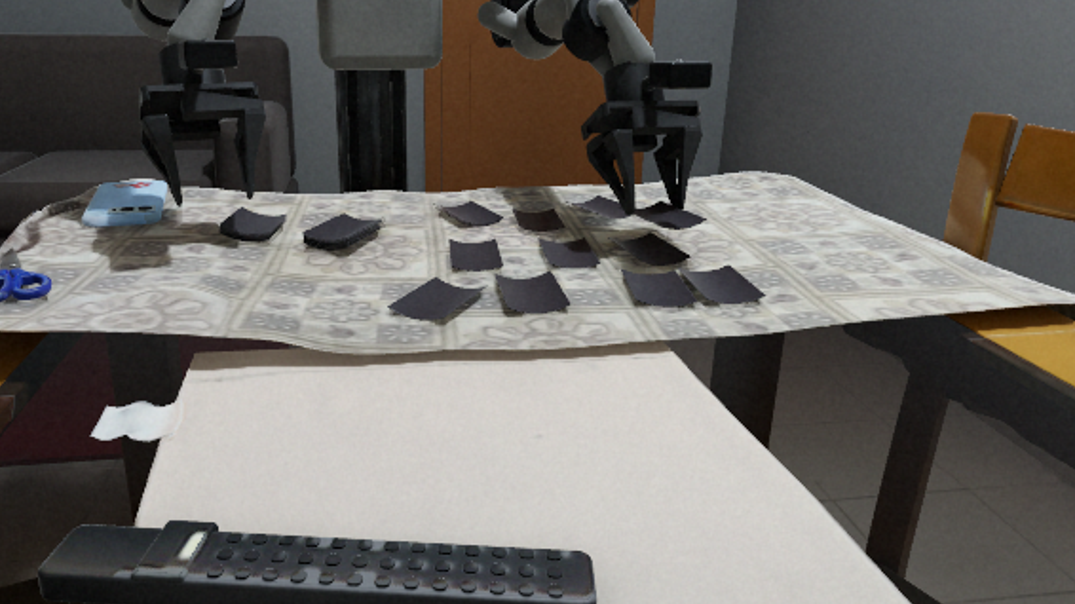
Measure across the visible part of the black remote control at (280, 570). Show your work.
True size ≈ 22.6 cm
Edge pixels: (47, 556), (596, 589)
Size in the image = √((596 − 47)² + (589 − 556)²) = 550 px
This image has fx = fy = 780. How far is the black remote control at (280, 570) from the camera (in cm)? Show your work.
Distance from the camera = focal length × true size ÷ size in the image = 780 × 22.6 ÷ 550 = 32.1 cm
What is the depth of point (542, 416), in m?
0.466
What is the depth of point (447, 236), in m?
0.800
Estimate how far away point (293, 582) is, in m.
0.309
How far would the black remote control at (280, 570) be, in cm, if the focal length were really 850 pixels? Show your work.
Distance from the camera = focal length × true size ÷ size in the image = 850 × 22.6 ÷ 550 = 34.9 cm
